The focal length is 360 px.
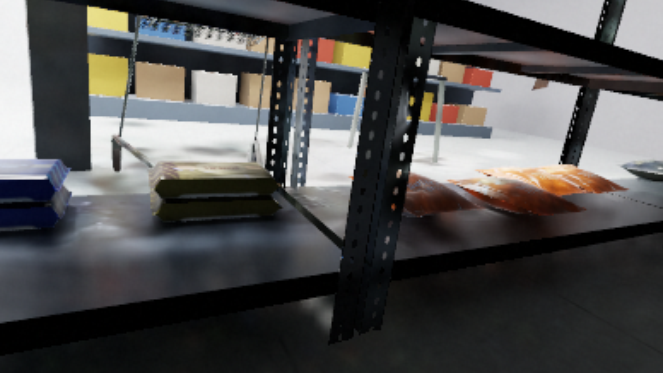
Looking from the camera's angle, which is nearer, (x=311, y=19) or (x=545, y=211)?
(x=311, y=19)

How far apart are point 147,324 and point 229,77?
2.361 meters

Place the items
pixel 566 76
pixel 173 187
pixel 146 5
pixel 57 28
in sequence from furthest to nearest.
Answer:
pixel 566 76, pixel 57 28, pixel 146 5, pixel 173 187

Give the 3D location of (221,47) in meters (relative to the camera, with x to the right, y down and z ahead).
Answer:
(-0.743, -0.938, 2.392)

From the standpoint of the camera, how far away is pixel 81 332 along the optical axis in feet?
1.242

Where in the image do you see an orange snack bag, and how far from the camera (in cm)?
(522,202), 81.5 cm

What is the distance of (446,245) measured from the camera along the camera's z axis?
0.650 meters

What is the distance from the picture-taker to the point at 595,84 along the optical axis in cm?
129.6

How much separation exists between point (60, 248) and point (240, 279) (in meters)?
0.246

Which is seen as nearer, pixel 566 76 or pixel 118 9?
pixel 118 9

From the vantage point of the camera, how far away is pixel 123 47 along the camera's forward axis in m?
2.413

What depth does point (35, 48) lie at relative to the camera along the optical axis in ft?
3.234

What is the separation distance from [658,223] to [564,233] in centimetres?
42.9

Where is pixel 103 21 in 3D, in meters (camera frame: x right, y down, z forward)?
(-1.347, -0.973, 2.075)

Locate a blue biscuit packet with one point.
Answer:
[9, 216]

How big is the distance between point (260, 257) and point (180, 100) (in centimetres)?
224.8

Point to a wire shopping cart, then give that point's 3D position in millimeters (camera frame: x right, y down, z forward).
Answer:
(117, 146), at (-689, -130, 1146)

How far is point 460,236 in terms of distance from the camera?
699 millimetres

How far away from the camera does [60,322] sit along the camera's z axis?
366mm

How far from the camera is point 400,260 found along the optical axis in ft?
1.881
